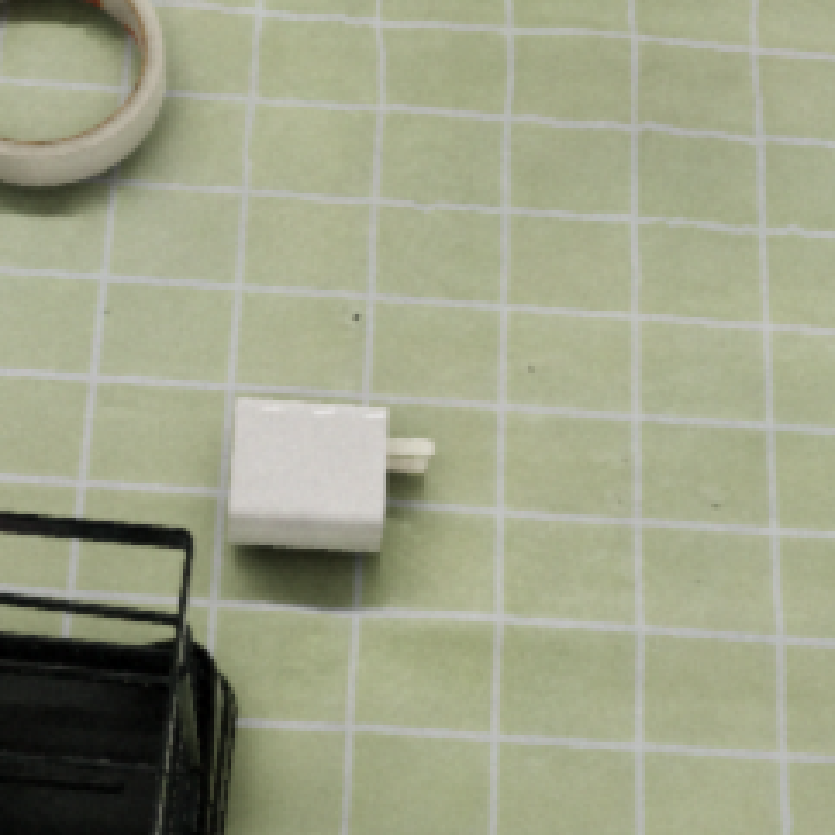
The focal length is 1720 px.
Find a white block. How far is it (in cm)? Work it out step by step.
Position in the image: (298, 457)
Edges: (326, 548), (336, 403)
Apparent size = sqrt((336 - 326)^2 + (548 - 403)^2) = 145 px
Physical size ≈ 4.8 cm
Distance from the camera = focal length * physical size / apparent size = 1720 * 4.8 / 145 = 56.9 cm
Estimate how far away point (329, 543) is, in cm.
56.5
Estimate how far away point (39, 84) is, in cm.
63.2
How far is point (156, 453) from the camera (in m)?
0.586
